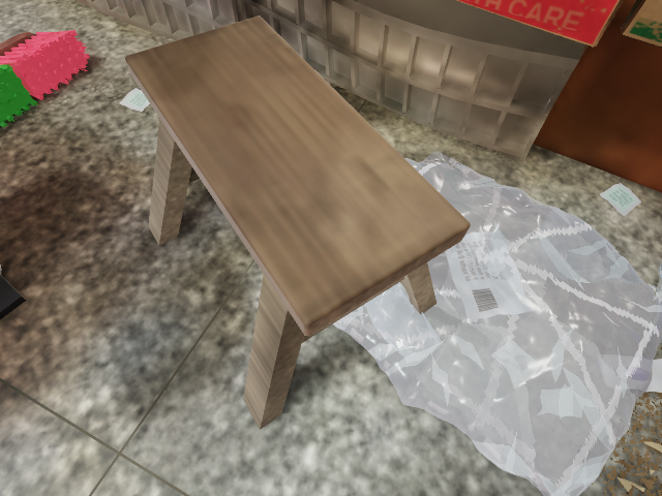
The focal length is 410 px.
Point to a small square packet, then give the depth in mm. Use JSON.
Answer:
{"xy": [625, 197], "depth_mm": 580}

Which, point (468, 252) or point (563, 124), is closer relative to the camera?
point (468, 252)

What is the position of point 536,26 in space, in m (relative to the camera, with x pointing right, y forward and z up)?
(0.204, 0.412, 0.220)

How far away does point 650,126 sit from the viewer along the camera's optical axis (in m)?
0.531

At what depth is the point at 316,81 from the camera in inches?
13.85

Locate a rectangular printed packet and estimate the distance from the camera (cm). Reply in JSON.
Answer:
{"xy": [471, 288], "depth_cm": 44.7}

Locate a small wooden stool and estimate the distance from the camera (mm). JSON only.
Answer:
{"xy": [242, 89], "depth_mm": 341}

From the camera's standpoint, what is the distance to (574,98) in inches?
21.65

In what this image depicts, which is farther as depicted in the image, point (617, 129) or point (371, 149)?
point (617, 129)

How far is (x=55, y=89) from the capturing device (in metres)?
0.640

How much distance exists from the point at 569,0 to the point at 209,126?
34.7 cm

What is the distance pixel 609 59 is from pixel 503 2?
18.5cm

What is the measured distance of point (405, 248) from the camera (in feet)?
0.875

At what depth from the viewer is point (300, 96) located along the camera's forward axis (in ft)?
1.116

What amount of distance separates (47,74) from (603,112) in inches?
31.15

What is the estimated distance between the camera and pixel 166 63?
35.4cm

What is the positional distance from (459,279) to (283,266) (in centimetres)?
26.2

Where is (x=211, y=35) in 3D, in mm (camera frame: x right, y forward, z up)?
(-109, 379, 194)

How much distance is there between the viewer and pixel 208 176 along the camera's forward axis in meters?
0.291

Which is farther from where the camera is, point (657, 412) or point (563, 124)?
point (563, 124)
